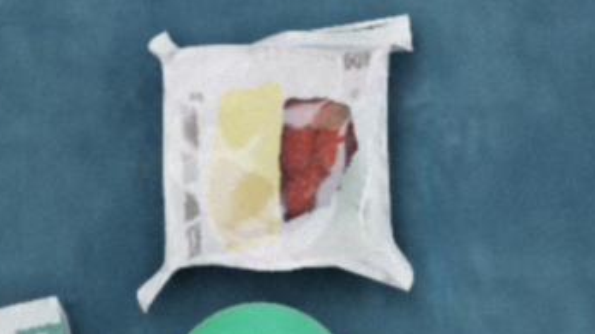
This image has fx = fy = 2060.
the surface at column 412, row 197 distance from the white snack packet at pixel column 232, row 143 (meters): 0.07
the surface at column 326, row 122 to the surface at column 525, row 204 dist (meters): 0.08
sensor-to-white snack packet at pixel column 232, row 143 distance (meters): 0.72
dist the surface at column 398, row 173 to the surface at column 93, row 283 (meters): 0.12
